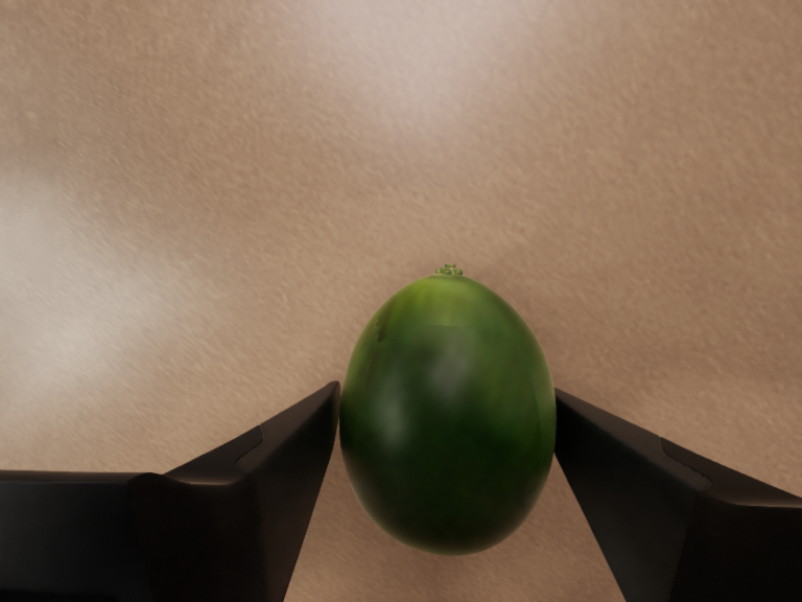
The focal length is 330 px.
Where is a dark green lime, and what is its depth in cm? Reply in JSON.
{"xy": [477, 476], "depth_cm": 6.8}
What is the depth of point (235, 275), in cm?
12.3
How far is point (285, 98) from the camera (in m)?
0.108
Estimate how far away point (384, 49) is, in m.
0.103
